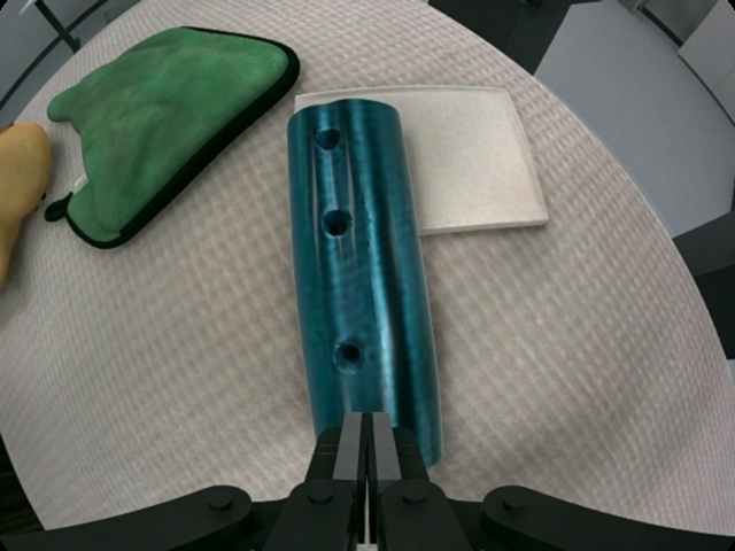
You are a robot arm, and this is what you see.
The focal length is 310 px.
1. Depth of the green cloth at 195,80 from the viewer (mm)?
166
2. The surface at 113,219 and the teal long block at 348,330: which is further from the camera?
surface at 113,219
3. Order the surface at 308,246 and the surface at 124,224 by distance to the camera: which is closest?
surface at 308,246
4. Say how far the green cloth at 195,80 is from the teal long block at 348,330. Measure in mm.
200
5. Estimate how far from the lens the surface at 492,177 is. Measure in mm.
154
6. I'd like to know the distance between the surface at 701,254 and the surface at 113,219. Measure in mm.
591
